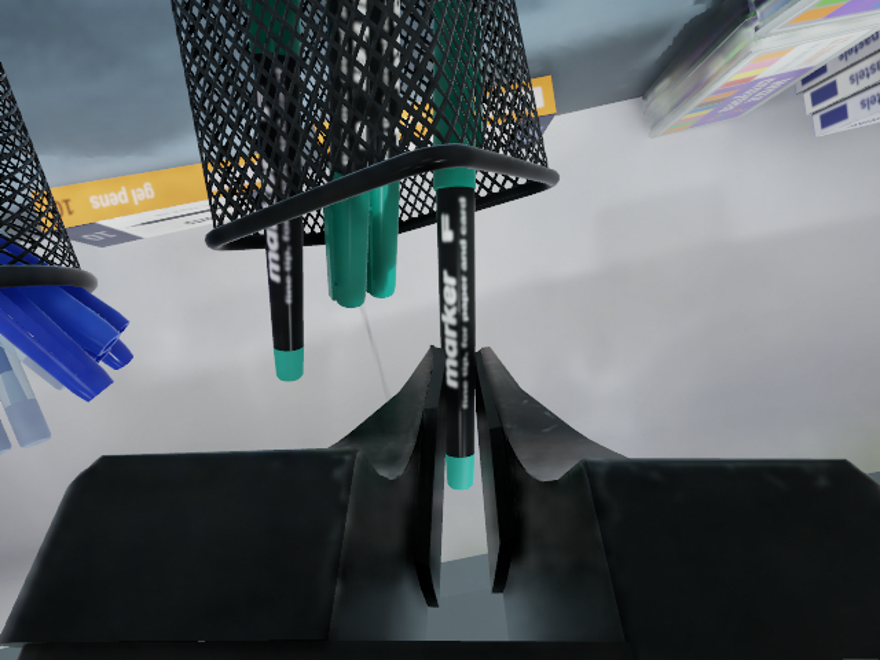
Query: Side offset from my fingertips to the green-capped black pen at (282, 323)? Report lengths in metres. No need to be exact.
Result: 0.05 metres to the left
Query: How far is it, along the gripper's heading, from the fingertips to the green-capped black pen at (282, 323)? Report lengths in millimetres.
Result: about 6 millimetres
